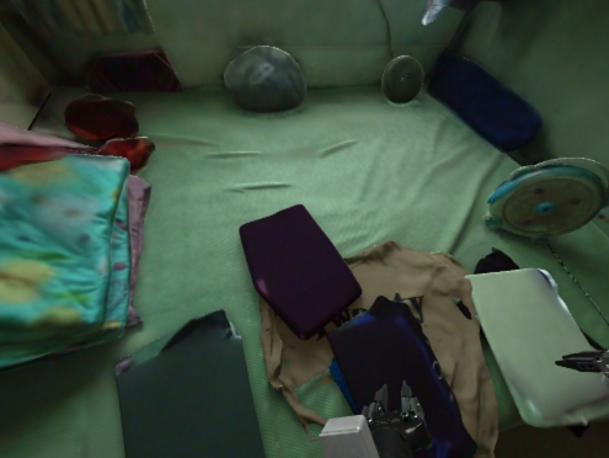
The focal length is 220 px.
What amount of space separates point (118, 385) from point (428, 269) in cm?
79.1

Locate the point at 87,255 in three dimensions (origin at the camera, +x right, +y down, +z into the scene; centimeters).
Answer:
(-45.8, 5.7, 46.9)

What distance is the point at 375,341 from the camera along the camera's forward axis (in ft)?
1.648

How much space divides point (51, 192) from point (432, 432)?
37.75 inches

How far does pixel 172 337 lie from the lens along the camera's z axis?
1.610 feet

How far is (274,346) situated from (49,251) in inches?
20.08

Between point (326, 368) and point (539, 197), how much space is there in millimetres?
788

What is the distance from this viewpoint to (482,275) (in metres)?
0.625

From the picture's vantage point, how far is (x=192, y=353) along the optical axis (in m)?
0.482

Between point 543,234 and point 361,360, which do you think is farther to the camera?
point 543,234

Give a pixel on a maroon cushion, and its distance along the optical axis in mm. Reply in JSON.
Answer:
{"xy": [135, 73], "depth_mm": 986}

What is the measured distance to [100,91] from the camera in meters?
0.997

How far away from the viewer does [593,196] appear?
0.617m

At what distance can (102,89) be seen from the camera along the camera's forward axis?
994 millimetres

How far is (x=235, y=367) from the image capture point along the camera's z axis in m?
0.480

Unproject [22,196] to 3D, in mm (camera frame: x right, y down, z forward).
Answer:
(-617, -71, 487)

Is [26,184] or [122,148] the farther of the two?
[122,148]

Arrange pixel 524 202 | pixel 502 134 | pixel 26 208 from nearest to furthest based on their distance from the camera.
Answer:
pixel 26 208 → pixel 524 202 → pixel 502 134
